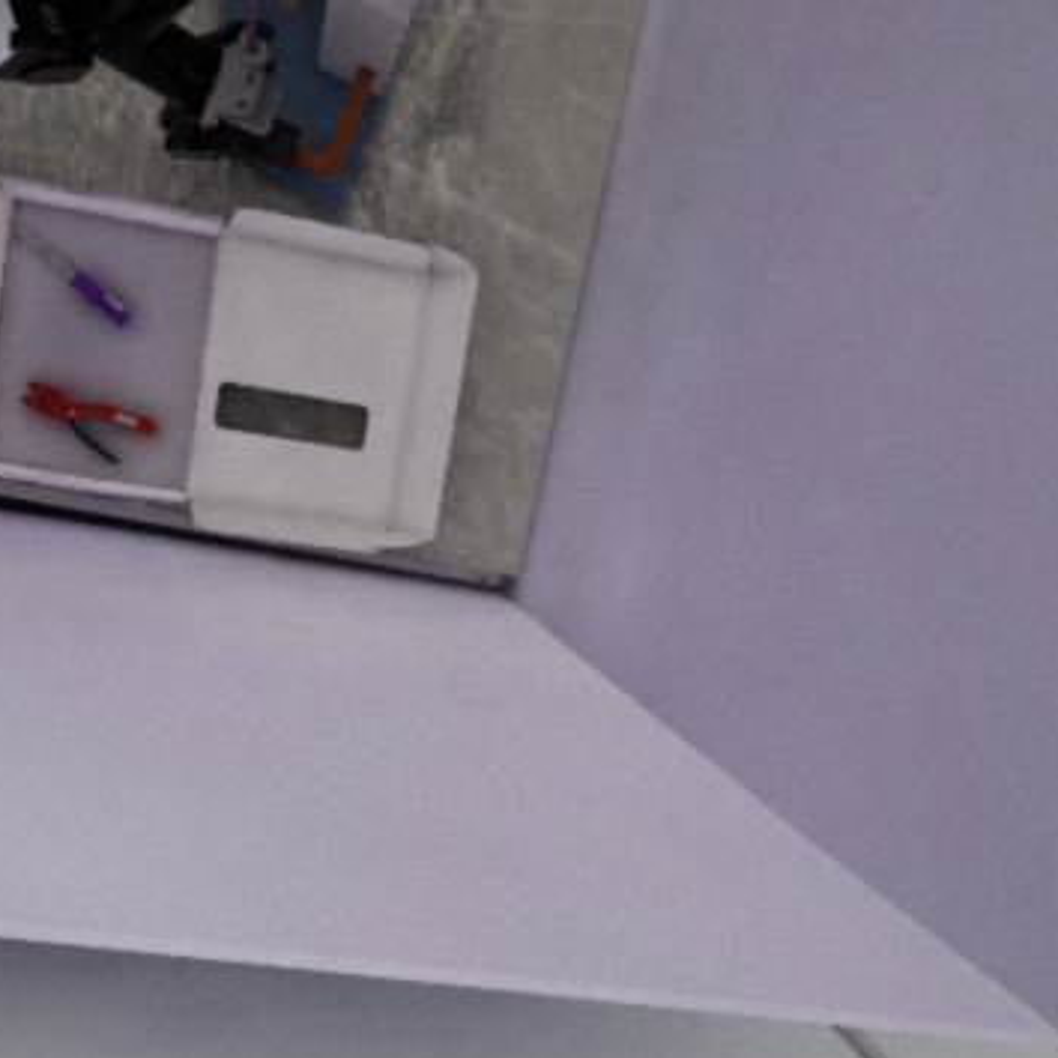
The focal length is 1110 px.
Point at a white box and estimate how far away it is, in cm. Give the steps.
Pixel: (348, 413)
Edges: (189, 504), (239, 209)
Span in pixels = √((239 − 189)² + (504 − 209)²) = 299 px
True span ≈ 28.2 cm
Distance = focal length × true span ÷ span in pixels = 1110 × 28.2 ÷ 299 = 104.7 cm
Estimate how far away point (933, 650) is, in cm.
48.1
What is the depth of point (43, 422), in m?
1.115
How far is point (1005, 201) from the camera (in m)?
0.488
